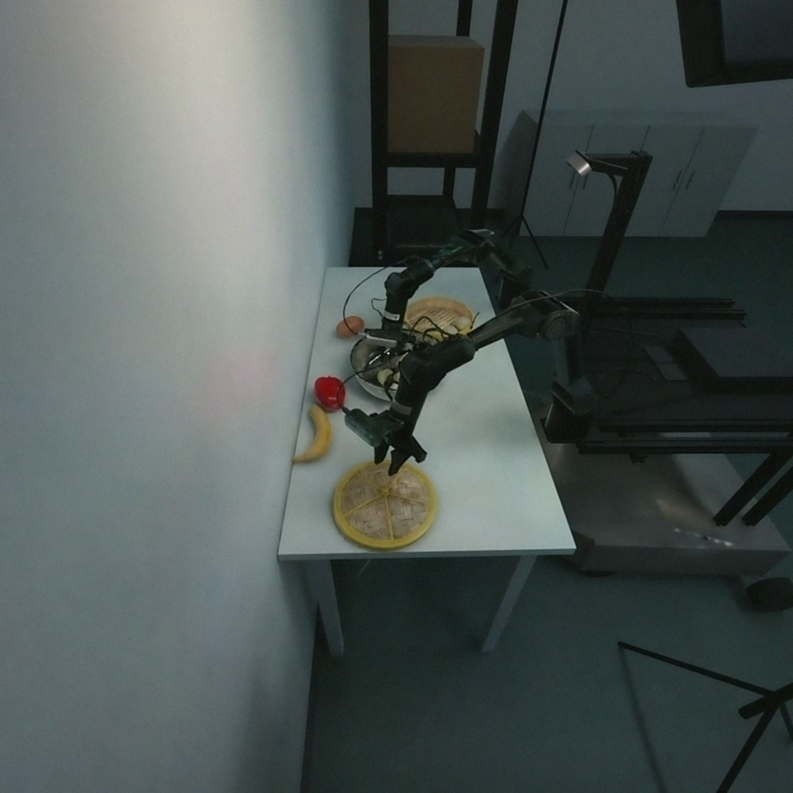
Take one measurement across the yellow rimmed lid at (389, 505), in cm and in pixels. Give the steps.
True span ≈ 21.9 cm
Endpoints: (332, 505), (436, 505)
Span in pixels = 436 - 332 = 104 px
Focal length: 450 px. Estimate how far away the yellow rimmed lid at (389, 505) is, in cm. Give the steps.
Distance = focal length * true span / span in pixels = 450 * 21.9 / 104 = 94.8 cm
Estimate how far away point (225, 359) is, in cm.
61.0
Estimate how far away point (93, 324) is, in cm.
32.8
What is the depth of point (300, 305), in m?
1.199
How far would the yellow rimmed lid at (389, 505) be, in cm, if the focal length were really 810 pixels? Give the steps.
Distance = focal length * true span / span in pixels = 810 * 21.9 / 104 = 170.6 cm
